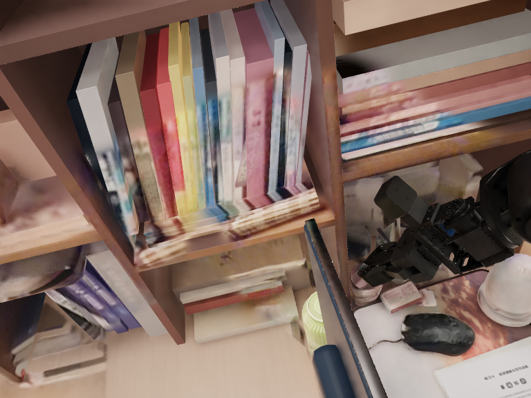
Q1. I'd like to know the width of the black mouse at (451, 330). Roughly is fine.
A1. It's about 7cm across.

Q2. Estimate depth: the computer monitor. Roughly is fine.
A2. The depth is 37cm.

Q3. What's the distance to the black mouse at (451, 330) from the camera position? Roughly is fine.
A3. Its depth is about 72cm.

